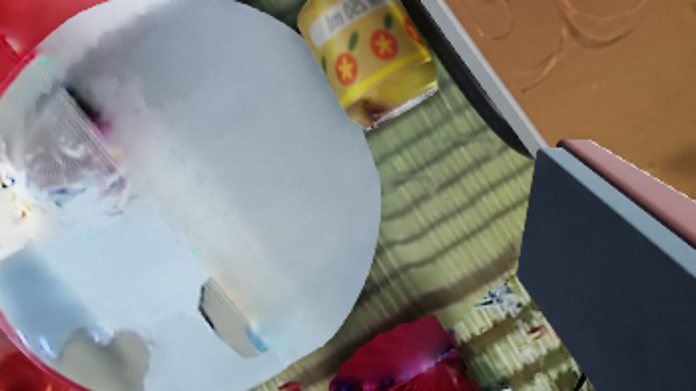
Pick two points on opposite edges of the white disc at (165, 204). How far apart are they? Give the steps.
Actual span ~ 27.3 cm
Endpoints: (55, 30), (275, 376)
Span in pixels = sqrt((275 - 55)**2 + (376 - 30)**2) = 410 px
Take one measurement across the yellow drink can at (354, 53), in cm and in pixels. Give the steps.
Actual span ~ 6.4 cm
Endpoints: (323, 71), (412, 21)
Span in pixels = sqrt((412 - 323)**2 + (71 - 21)**2) = 102 px
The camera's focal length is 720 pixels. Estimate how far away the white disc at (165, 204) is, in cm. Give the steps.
Depth = focal length * actual span / span in pixels = 720 * 27.3 / 410 = 47.9 cm
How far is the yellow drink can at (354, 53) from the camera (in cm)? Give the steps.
Depth = focal length * actual span / span in pixels = 720 * 6.4 / 102 = 45.2 cm
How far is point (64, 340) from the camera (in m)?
0.460
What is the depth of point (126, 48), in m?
0.455
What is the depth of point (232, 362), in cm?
49.3
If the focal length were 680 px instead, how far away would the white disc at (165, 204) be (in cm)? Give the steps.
Depth = focal length * actual span / span in pixels = 680 * 27.3 / 410 = 45.3 cm
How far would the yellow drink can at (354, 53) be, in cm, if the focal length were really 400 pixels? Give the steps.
Depth = focal length * actual span / span in pixels = 400 * 6.4 / 102 = 25.1 cm
